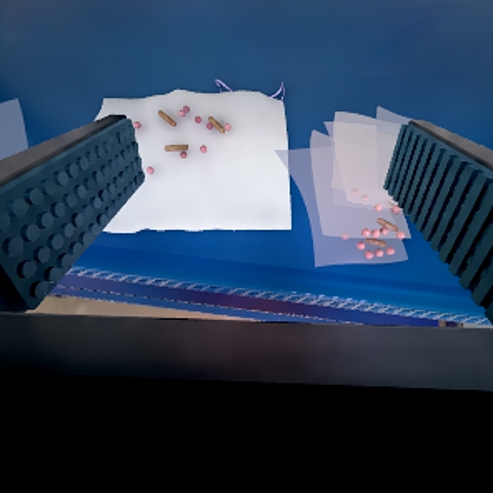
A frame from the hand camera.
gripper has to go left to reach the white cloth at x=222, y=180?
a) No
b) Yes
b
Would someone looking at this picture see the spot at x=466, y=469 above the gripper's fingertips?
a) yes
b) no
b
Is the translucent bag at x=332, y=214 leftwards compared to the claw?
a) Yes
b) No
b
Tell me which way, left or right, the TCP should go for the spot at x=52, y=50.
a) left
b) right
a
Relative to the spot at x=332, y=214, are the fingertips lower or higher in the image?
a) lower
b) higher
b
